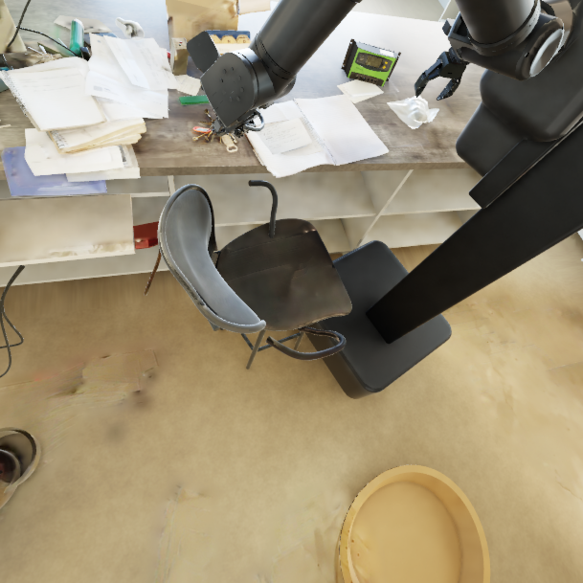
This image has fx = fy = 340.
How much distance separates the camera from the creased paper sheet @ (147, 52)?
4 feet
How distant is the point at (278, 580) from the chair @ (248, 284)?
4 feet
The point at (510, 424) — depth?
6 feet
